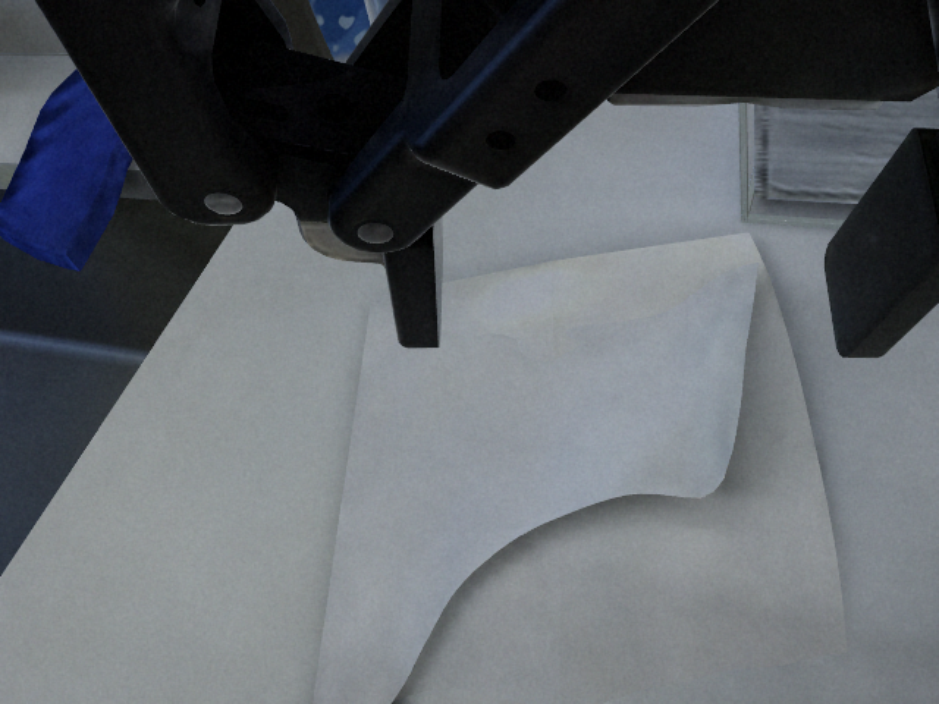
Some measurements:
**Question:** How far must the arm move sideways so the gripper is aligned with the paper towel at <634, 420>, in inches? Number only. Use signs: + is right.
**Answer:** +0.8

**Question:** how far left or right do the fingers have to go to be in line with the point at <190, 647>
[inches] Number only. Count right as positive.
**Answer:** -4.5

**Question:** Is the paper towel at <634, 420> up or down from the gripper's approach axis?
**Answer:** up

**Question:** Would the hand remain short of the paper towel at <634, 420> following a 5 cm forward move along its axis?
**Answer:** Yep.

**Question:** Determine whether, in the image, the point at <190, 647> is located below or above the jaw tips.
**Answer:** Below.

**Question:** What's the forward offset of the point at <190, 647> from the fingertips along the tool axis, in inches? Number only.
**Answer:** 5.6

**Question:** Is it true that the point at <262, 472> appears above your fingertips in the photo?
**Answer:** Nope.

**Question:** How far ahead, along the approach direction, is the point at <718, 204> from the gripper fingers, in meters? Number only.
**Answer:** 0.140

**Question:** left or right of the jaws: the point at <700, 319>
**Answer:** right

